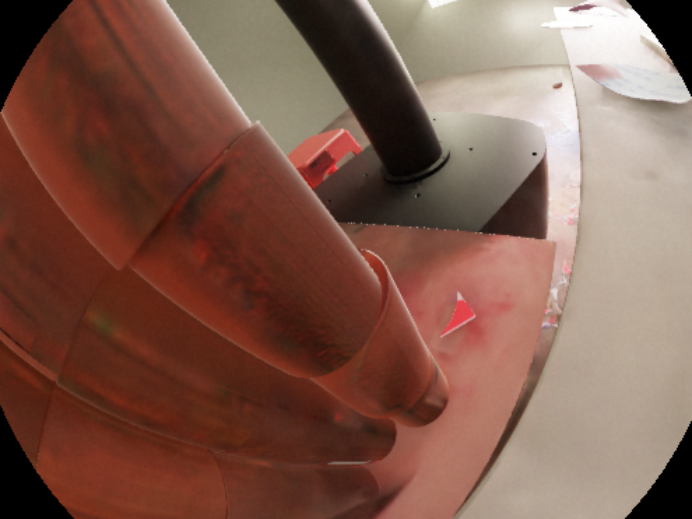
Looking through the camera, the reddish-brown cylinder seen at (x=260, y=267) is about 8cm away.
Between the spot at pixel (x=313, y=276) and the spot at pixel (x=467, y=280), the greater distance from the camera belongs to the spot at pixel (x=467, y=280).
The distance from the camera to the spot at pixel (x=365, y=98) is 46cm.
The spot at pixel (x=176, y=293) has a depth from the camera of 7cm.
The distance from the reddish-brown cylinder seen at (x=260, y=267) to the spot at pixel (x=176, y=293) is 3cm.
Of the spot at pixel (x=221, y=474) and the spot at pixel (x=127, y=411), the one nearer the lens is the spot at pixel (x=127, y=411).
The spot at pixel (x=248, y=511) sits 9cm from the camera.
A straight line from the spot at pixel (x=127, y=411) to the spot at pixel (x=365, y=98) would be 56cm long.
